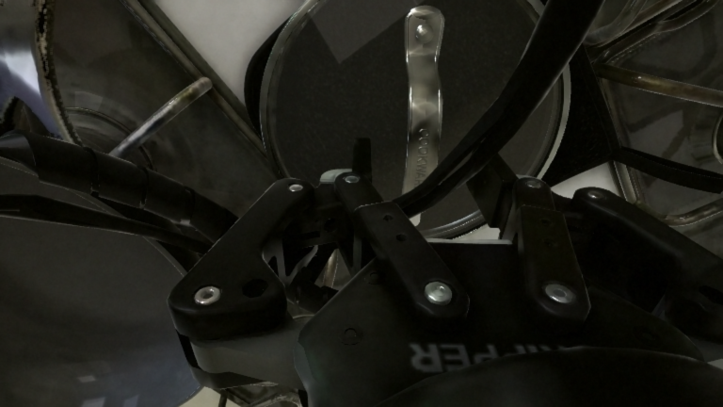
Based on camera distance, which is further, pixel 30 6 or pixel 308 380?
pixel 30 6

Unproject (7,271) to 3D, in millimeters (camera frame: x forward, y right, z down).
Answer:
(228, -223, 43)

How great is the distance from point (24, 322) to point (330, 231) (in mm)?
266

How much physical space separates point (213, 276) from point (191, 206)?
1.91 inches

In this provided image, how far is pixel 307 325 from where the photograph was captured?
0.247ft

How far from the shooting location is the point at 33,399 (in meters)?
0.24

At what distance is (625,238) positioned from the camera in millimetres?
115

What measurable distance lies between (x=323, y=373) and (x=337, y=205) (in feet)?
0.20

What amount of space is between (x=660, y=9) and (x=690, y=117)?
97 millimetres

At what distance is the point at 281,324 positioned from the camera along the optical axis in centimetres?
8.3

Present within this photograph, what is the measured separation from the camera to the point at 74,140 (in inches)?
5.14

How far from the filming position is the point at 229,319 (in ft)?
0.25

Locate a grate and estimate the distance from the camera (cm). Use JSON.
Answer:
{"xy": [132, 142], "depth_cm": 18.6}

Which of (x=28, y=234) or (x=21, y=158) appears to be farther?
(x=28, y=234)

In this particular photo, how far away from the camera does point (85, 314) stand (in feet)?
0.82

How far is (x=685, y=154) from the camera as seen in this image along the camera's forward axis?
254 mm

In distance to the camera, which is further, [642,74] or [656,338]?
[642,74]

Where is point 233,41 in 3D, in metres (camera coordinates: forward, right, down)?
(0.196, -0.069, -0.087)
